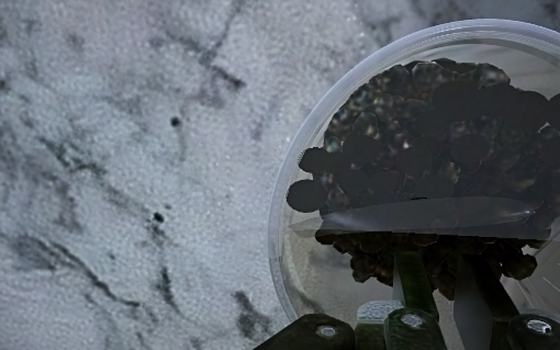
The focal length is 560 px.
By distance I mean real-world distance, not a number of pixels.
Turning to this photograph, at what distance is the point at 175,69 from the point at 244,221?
80 mm

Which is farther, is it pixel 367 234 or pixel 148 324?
pixel 148 324

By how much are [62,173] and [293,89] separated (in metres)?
0.123

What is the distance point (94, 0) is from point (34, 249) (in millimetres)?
131

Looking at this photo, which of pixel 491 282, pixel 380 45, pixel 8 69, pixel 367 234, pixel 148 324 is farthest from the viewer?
pixel 148 324

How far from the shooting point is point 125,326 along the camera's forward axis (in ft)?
0.984

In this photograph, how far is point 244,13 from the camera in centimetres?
24.8

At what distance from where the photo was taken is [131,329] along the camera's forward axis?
0.985 feet

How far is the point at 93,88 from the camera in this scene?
0.264 meters

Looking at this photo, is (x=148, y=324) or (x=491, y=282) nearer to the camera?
(x=491, y=282)

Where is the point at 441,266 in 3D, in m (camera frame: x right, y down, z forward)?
(0.053, 0.030, 0.180)

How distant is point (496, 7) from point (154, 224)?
189 millimetres

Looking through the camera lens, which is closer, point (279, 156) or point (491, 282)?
point (491, 282)

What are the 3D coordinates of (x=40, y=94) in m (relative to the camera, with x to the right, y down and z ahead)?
(-0.114, -0.038, 0.268)

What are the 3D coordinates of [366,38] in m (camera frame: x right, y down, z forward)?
(0.038, -0.060, 0.246)

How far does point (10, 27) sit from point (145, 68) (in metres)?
0.065

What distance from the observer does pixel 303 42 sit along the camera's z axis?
9.79 inches

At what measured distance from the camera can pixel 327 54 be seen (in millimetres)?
249

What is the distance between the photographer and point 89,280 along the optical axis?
294 mm

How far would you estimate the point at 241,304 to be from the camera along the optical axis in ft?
0.950

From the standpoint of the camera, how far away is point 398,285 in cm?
15.0

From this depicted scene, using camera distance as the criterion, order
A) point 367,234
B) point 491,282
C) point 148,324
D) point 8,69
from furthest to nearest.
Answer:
point 148,324 → point 8,69 → point 367,234 → point 491,282

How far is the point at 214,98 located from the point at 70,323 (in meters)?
0.148
